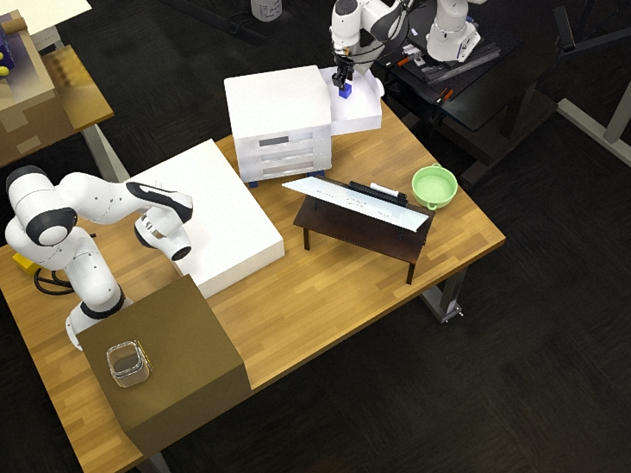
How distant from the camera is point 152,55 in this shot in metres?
3.943

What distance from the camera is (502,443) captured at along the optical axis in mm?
2840

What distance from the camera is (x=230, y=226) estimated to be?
2.390 m

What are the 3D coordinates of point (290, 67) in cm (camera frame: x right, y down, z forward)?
(-13.1, -90.3, 388.0)

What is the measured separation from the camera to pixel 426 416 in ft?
9.513

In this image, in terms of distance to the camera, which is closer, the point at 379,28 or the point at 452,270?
the point at 379,28

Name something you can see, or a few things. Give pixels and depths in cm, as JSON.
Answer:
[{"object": "clear plastic jar", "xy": [123, 364], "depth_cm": 198.8}, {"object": "whiteboard", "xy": [325, 189], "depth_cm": 222.4}, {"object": "light green bowl", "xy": [440, 183], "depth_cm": 256.4}]

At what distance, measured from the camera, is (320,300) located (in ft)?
7.770

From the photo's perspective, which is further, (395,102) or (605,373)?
(395,102)

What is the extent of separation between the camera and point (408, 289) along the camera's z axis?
2.382 meters

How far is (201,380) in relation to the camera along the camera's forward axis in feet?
6.443

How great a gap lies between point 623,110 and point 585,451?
5.065 ft

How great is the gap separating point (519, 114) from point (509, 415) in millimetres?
1297

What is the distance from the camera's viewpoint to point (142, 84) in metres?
3.838

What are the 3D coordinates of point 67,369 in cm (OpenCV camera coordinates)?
(-77.0, 41.3, 226.2)

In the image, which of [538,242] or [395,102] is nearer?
[538,242]

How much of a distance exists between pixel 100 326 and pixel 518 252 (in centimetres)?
196.0

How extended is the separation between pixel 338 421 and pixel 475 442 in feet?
1.773
